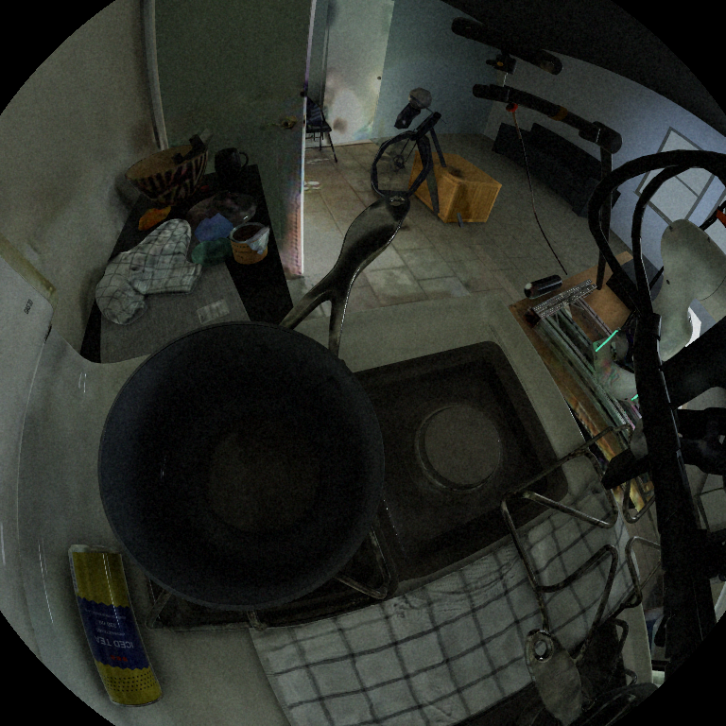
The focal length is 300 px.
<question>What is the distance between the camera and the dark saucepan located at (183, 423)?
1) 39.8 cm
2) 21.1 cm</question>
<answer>2</answer>
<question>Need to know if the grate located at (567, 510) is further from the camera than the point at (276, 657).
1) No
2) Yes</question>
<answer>2</answer>
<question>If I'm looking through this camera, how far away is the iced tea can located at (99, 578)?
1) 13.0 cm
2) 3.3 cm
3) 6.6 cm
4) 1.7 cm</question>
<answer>1</answer>
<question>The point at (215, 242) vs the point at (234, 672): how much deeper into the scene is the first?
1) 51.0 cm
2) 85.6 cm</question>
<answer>1</answer>
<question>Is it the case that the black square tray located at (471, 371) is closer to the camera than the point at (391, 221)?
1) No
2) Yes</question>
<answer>1</answer>
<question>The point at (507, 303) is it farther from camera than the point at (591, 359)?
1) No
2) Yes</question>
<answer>2</answer>
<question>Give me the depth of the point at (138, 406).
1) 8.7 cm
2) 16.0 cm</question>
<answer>2</answer>
